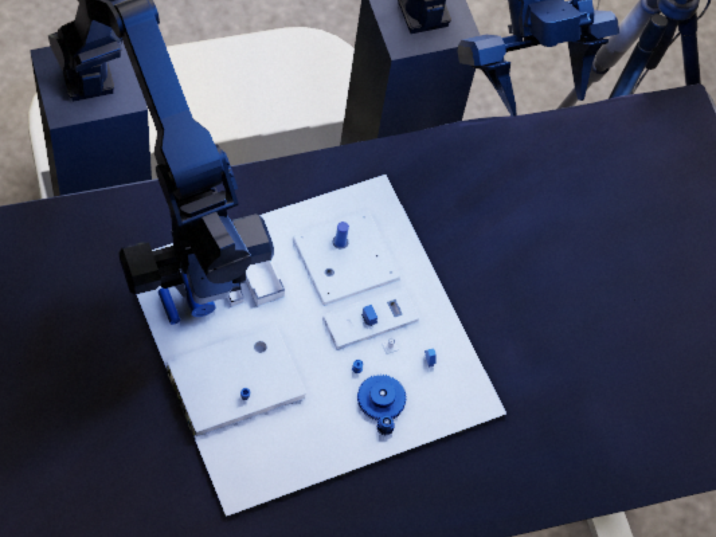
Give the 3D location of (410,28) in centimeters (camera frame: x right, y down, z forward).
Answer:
(7.5, -34.7, 224.3)

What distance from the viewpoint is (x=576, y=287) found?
2.073 meters

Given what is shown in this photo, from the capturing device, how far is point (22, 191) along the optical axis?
3.068 meters

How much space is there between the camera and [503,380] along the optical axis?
199.7 centimetres

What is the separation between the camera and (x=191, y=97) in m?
2.852

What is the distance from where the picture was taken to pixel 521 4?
71.56 inches

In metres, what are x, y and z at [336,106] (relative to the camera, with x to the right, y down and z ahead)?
(-0.040, -0.301, 2.870)

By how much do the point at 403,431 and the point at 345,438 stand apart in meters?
0.074

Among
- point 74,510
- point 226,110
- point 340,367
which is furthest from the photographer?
point 226,110

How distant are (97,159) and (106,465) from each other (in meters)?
0.526

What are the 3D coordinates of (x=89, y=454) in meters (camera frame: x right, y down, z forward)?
(-0.335, 0.232, 1.895)

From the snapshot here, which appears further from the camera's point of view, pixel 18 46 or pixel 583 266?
pixel 18 46

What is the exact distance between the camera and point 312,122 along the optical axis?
9.345 ft

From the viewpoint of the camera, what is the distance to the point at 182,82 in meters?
2.866

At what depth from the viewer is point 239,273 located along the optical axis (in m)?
1.798

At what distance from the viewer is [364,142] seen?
7.066 ft

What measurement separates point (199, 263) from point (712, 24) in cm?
197.1

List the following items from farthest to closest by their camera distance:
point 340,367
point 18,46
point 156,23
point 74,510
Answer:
1. point 18,46
2. point 340,367
3. point 74,510
4. point 156,23

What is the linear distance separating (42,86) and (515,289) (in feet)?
2.361

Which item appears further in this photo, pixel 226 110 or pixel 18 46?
pixel 18 46

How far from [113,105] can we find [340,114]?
78.0cm

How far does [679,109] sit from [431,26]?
373 mm

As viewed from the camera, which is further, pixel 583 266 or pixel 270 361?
pixel 583 266
